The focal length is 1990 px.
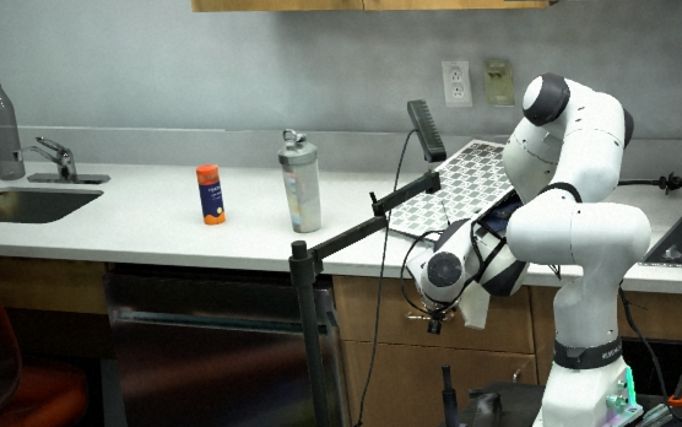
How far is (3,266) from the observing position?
478.5cm

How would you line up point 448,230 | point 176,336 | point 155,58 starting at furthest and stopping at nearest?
point 155,58 → point 176,336 → point 448,230

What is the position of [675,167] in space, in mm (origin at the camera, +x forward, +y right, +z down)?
(4551, 767, -106)

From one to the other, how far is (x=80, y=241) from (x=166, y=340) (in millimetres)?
324

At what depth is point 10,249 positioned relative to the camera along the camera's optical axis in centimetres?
473.2

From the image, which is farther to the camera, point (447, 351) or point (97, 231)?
point (97, 231)

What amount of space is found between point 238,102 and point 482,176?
82.2 centimetres

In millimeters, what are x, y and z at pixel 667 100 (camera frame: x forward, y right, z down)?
(4524, 746, -259)

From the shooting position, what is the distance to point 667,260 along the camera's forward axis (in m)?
4.054

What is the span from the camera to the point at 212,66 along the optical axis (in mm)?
5063

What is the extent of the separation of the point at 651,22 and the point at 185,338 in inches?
50.47

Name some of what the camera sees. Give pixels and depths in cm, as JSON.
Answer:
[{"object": "orange blue cylindrical container", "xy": [206, 184], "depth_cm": 464.7}, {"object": "water bottle", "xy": [1, 103], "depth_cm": 521.0}, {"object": "shaker bottle", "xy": [304, 173], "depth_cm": 448.1}]

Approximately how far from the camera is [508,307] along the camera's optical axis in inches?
164.31

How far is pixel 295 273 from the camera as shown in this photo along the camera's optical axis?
3.593 metres

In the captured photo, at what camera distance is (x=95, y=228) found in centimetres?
476.7

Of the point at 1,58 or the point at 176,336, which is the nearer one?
the point at 176,336

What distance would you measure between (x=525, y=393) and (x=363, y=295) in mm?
604

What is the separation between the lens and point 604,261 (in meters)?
3.438
